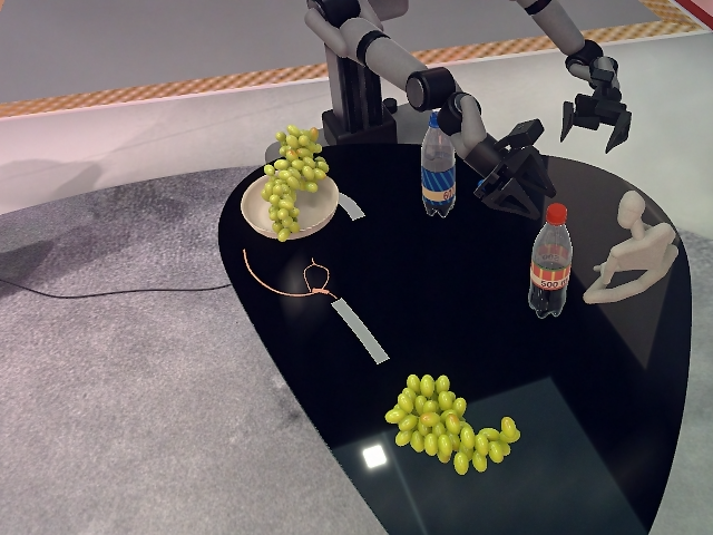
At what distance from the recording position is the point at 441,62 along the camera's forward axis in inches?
107.16

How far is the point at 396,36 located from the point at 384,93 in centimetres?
33.8

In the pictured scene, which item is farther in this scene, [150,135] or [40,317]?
[150,135]

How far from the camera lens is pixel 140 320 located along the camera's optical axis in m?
2.039

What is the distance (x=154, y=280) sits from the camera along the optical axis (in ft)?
6.994

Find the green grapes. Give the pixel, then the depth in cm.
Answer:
(421, 410), 124.1 cm

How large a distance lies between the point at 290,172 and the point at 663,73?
1485mm

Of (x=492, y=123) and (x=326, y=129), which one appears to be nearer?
(x=326, y=129)

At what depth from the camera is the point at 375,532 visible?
1.602 metres

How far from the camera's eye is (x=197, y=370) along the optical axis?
6.283ft

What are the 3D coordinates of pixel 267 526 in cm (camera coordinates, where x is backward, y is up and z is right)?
(-163.0, -50.6, -17.3)

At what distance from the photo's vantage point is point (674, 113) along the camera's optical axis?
7.979 feet

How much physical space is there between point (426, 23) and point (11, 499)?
2.015 meters

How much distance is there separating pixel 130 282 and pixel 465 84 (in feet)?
3.976

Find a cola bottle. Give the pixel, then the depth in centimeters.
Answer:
[432,149], 152.7 centimeters

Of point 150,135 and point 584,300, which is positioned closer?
point 584,300

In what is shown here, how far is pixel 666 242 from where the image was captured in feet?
4.389

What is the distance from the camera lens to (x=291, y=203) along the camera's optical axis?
1.566 metres

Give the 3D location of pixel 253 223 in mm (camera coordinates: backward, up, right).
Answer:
(-1671, 88, -207)
